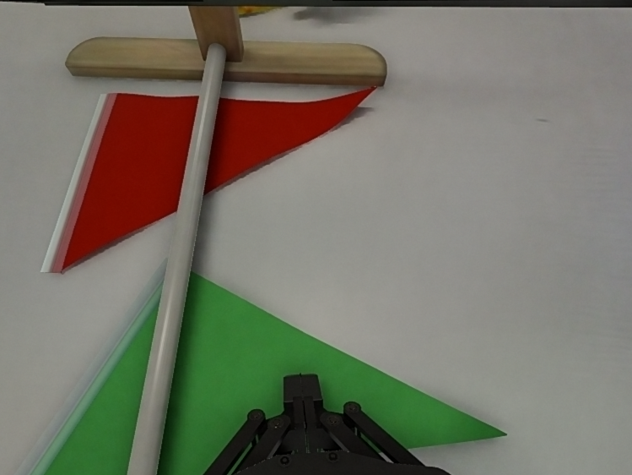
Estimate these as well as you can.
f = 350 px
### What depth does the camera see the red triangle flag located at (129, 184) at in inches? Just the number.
8.5

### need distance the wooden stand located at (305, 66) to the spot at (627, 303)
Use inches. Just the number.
9.1

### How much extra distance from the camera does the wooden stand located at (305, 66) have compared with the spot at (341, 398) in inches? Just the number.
3.2

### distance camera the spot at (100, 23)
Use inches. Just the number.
11.1

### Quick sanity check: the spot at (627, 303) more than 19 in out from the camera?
no

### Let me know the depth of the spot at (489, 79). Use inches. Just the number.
10.5

